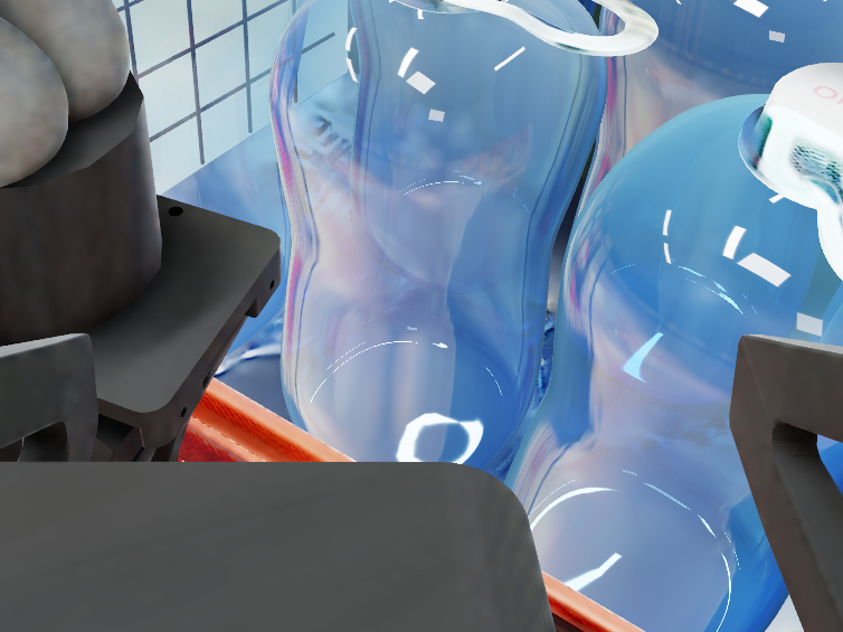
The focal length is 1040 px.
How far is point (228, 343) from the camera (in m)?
0.284
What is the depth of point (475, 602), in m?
0.053
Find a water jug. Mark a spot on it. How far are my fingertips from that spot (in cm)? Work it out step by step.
Where the fingertips would meet: at (414, 377), depth ~ 14.6 cm
Water jug: at (442, 209), depth ~ 38.7 cm
Forward = object depth - fingertip depth = 38.7 - 14.6 = 24.1 cm
Right of the fingertips ~ 2.2 cm
Down from the fingertips ~ -2.5 cm
Distance = sqrt(forward**2 + right**2 + down**2) = sqrt(24.1**2 + 2.2**2 + (-2.5)**2) = 24.3 cm
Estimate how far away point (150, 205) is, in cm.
24.5
